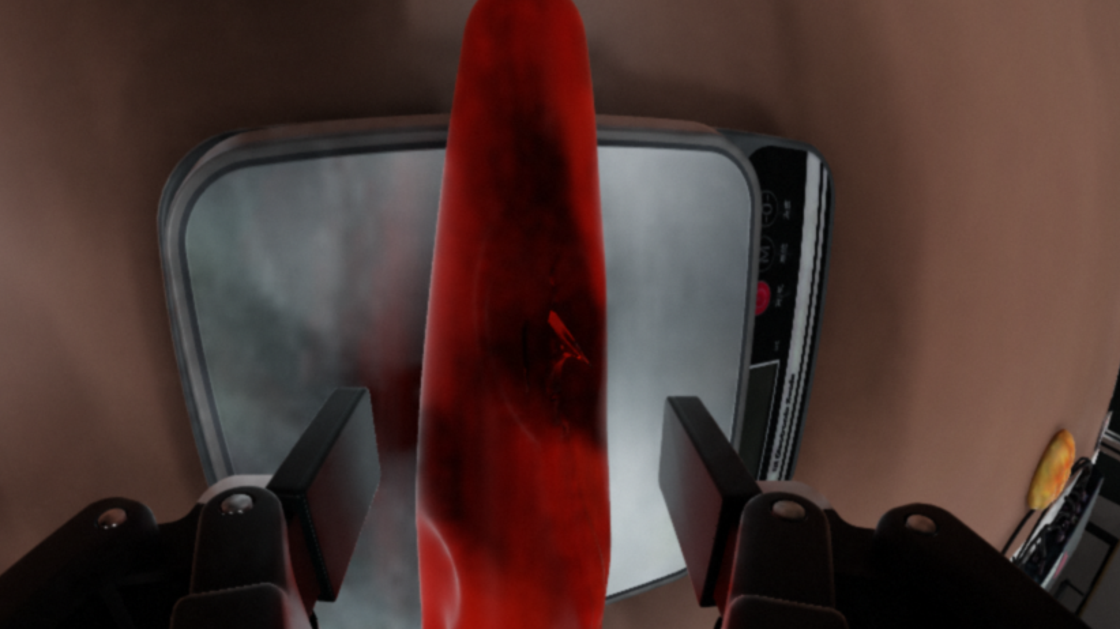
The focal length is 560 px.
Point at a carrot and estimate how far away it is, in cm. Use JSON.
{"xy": [491, 576], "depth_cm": 9.6}
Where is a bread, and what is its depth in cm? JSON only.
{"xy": [1043, 488], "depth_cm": 42.0}
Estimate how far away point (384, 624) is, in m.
0.14
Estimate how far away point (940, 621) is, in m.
0.06
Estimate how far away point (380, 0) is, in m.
0.12
